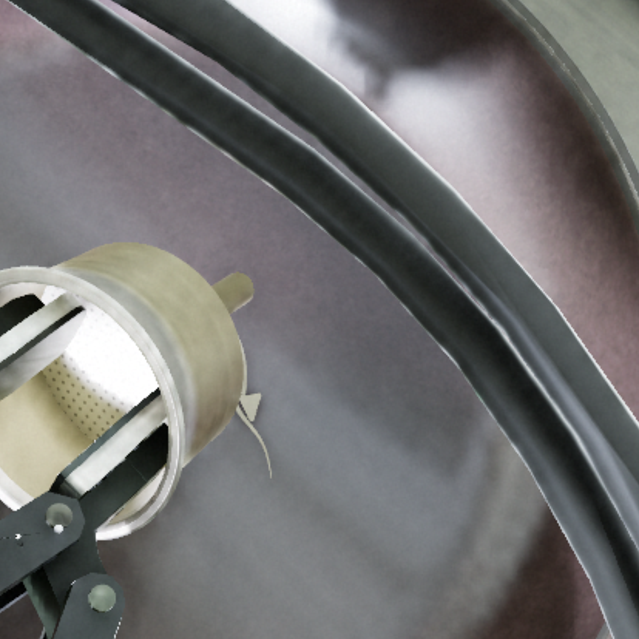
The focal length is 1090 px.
Please report the distance between the lens and pixel (213,392). Use cm. Leave out the unit. 25.8
Depth reading at pixel (135,297), in cm? Leave out the unit. 24.6
Looking at this photo, is pixel (480,229) or pixel (448,615) farther from where the picture was taken? pixel (448,615)
Give me the range from the camera to pixel (451,624). Use cm. Leave out the unit. 34.2
How far off is pixel (622,236) from whoever took this picture, in cm? Leave out the unit. 34.3
Depth estimate for pixel (539,635), please. Use cm. Leave out the unit. 32.2
Distance between pixel (622,236) and pixel (135,297) please
Use cm. Leave out the unit. 16.7
How far apart, point to point, are pixel (480,229) and pixel (539,635), in cm? Leave out the unit. 25.8
